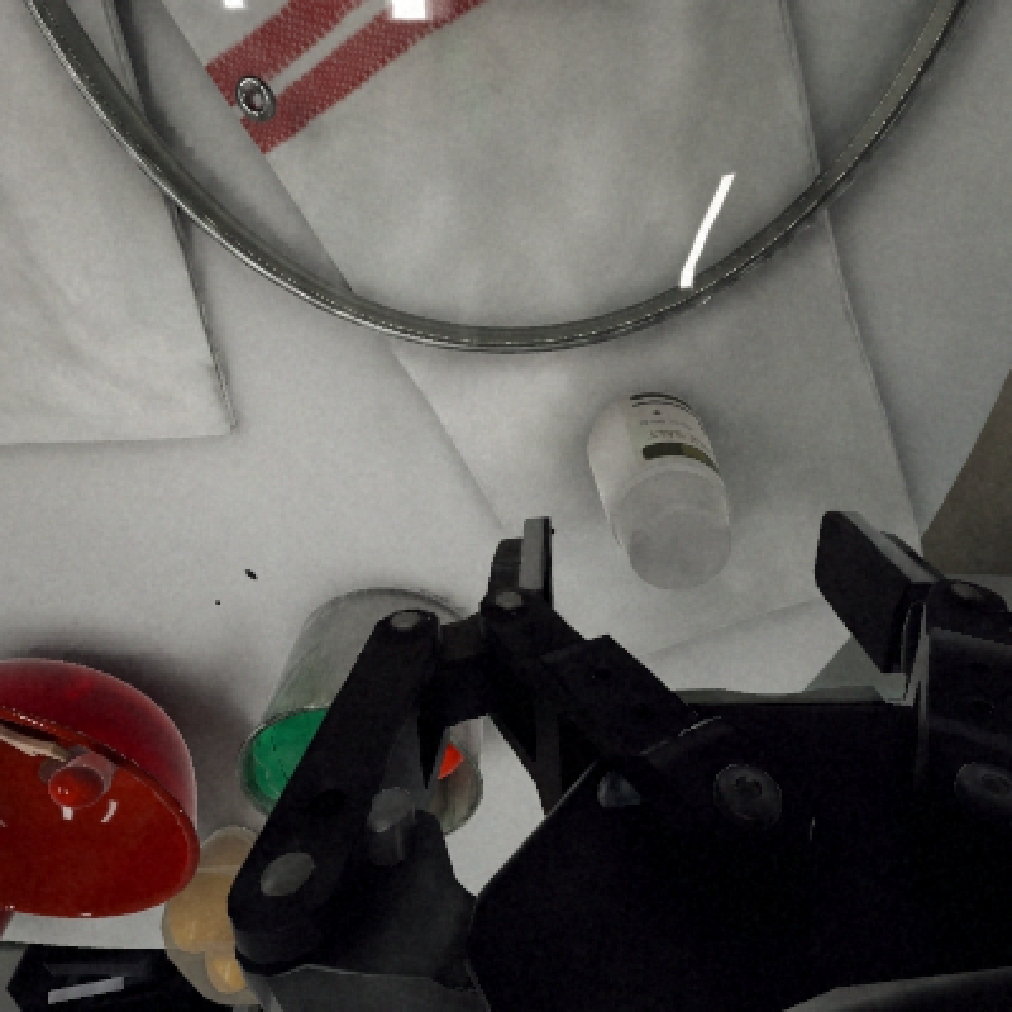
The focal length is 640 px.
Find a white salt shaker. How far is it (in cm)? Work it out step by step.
Location: (661, 428)
Edge pixels: (596, 483), (710, 442)
Size in the image = √((710 - 596)² + (483 - 442)²) = 121 px
Physical size ≈ 3.8 cm
Distance = focal length · physical size / size in the image = 640 · 3.8 / 121 = 20.1 cm
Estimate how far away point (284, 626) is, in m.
0.295
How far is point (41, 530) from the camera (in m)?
0.268
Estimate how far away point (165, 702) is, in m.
0.323
